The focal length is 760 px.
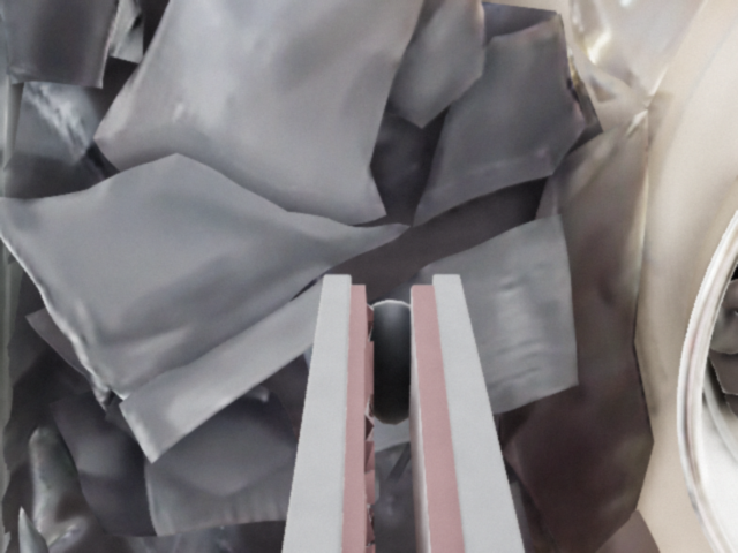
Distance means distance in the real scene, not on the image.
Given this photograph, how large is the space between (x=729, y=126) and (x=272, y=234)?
141 millimetres

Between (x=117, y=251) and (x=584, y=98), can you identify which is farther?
(x=584, y=98)

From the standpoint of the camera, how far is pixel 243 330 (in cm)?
17.0

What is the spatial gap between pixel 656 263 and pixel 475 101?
83mm

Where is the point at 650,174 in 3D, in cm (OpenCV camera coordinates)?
(8.4, -3.0, 22.6)

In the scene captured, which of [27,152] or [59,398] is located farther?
[59,398]

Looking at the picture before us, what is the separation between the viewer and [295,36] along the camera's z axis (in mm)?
165

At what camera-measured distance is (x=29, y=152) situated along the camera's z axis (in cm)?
18.7

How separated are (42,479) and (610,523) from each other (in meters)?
0.181

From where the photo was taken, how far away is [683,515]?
26.4 centimetres

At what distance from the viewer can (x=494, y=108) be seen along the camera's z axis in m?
0.196

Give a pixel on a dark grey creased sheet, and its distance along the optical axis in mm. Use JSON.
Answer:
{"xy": [149, 259], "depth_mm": 159}

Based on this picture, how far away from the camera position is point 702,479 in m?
0.202

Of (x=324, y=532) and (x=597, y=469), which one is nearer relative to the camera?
(x=324, y=532)

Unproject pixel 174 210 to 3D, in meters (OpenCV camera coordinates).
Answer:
(-0.041, -0.014, 0.160)

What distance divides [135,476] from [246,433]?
0.115ft

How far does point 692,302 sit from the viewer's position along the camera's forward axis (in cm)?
22.2

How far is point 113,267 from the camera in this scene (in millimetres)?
156
